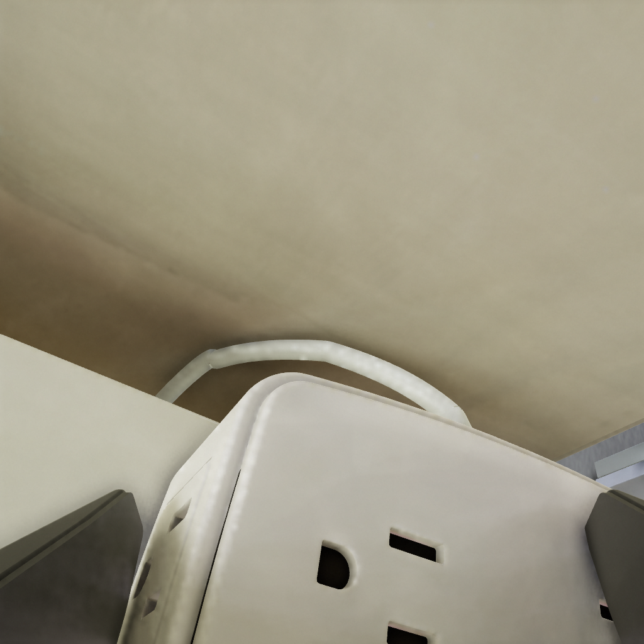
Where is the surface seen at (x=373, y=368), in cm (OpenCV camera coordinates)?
(1.3, 1.2, 17.7)

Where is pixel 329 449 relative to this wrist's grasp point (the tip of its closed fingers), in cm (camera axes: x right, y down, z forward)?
(-0.6, -1.2, -1.2)

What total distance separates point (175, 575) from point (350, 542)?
0.93 inches

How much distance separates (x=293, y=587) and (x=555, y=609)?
0.144 feet

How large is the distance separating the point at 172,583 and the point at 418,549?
3.6 cm

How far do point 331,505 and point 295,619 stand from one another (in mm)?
16

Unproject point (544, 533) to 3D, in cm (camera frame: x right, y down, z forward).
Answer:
(3.6, 3.4, 11.1)

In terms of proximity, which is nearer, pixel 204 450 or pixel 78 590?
pixel 78 590

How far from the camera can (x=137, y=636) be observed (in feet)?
0.31

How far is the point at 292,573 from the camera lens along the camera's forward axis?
0.289 ft

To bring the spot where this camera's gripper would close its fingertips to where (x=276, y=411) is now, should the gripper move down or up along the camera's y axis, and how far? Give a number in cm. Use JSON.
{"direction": "up", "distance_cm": 1.8}

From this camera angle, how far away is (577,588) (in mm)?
109

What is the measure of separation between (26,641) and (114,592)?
28 millimetres

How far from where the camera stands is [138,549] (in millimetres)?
113

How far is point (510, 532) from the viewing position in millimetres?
108

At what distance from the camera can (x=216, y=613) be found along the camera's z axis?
81 millimetres

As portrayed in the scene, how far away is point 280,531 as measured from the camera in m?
0.09

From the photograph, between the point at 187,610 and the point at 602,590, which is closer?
the point at 187,610

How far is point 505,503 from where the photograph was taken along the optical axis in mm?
111

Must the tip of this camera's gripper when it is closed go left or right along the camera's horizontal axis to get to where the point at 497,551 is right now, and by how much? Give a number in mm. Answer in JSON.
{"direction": "right", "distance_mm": 20}

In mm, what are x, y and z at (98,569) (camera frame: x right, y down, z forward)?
(-30, 33, 93)

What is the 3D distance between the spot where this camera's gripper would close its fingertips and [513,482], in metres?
0.03

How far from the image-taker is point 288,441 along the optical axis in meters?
0.10
